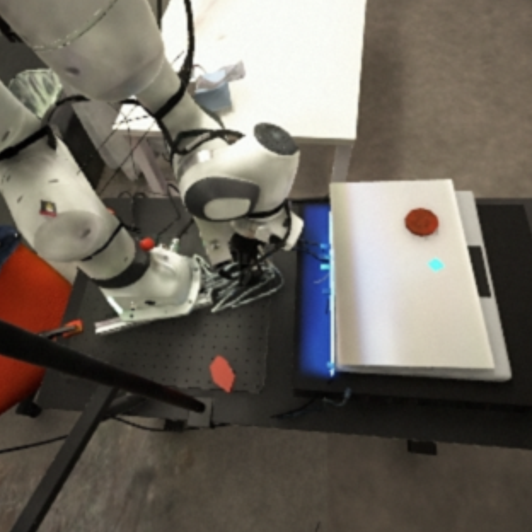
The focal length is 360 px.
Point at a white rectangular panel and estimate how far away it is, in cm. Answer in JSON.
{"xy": [415, 297], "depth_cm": 65.2}
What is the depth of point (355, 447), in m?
1.343
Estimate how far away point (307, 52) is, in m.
1.199
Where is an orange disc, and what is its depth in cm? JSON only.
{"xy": [416, 224], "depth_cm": 70.6}
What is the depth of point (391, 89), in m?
2.120
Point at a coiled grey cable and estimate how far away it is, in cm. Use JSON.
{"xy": [225, 292], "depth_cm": 82.4}
